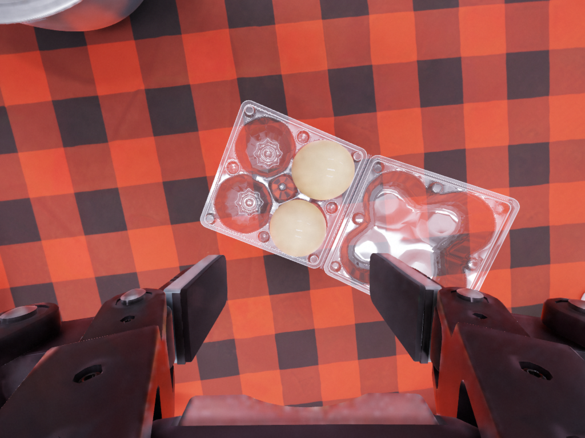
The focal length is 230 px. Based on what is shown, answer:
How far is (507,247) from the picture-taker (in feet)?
0.731

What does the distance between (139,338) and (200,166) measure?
19.7 centimetres

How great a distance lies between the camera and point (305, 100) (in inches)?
7.96

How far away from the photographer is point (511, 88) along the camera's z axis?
20.6 cm

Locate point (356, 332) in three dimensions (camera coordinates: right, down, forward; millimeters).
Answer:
(65, 115, 229)

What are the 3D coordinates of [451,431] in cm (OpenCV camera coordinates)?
(1.7, 2.3, 2.4)

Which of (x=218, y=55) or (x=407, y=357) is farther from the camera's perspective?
(x=407, y=357)

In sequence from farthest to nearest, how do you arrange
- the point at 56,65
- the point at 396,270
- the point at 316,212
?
the point at 56,65, the point at 316,212, the point at 396,270

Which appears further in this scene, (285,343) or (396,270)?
(285,343)

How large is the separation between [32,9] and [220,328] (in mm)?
255

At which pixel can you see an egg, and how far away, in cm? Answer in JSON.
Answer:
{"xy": [295, 236], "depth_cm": 14.8}

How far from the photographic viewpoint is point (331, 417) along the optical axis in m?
0.026

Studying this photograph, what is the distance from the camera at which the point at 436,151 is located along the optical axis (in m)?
0.210

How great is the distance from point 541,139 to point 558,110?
2.9 centimetres

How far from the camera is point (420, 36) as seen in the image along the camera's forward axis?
7.82 inches

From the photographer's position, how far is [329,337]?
9.00 inches

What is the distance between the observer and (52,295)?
0.216 meters

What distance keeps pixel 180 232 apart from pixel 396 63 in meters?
0.250
